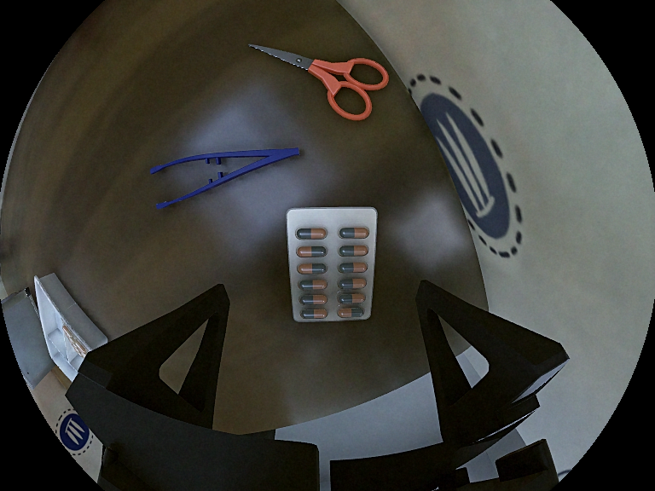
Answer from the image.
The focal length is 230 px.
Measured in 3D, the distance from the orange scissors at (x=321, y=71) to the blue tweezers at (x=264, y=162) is 2.7 inches.
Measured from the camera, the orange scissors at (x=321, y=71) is 4.4 inches away.
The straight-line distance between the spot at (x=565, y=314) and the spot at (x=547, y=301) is 0.6 inches.
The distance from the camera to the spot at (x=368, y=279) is 6.2 inches.
